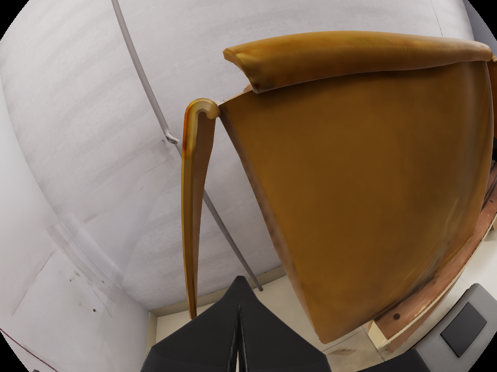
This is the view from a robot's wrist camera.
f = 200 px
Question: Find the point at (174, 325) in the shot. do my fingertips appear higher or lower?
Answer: Higher

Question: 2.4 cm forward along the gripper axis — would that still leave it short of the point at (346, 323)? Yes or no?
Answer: No

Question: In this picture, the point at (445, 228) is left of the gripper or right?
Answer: Right

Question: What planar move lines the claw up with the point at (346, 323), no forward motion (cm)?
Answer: Right by 9.2 cm, then down by 7.0 cm

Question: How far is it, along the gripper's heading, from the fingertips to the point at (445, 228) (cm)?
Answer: Approximately 0.5 cm

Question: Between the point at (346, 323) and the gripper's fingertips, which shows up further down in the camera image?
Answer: The point at (346, 323)

